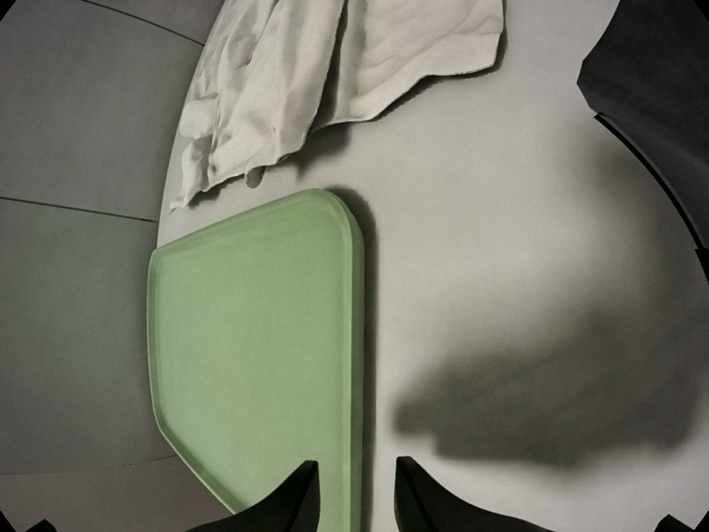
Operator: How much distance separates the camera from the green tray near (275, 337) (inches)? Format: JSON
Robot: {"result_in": 7.0}
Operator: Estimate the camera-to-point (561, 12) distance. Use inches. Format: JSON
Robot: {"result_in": 3.3}
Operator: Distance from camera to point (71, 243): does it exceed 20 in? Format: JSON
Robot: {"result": false}
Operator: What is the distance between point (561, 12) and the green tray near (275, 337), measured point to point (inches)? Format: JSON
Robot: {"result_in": 9.8}
